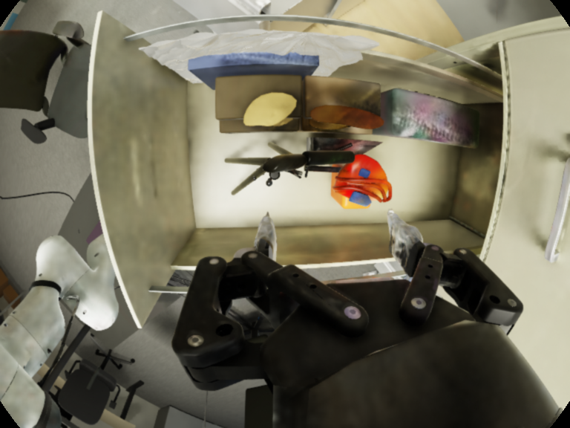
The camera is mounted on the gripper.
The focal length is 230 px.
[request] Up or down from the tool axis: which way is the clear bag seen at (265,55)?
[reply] Up.
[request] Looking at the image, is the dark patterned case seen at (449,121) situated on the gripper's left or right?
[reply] Right.
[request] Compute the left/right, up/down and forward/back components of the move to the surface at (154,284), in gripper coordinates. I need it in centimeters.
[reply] 21.2cm to the left, 12.2cm down, 5.3cm forward.
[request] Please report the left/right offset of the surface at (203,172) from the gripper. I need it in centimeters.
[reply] 19.9cm to the left.
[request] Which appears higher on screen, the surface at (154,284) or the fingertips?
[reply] The fingertips.
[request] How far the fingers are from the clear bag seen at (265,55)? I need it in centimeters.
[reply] 22.6cm.
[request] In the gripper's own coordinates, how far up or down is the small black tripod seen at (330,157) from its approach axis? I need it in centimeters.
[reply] 3.3cm up.
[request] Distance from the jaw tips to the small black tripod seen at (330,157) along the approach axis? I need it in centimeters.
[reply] 9.7cm.
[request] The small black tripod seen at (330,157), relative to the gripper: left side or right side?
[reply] Right.
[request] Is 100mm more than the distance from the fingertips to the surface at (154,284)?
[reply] Nope.
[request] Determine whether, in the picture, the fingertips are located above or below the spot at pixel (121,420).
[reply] Above.
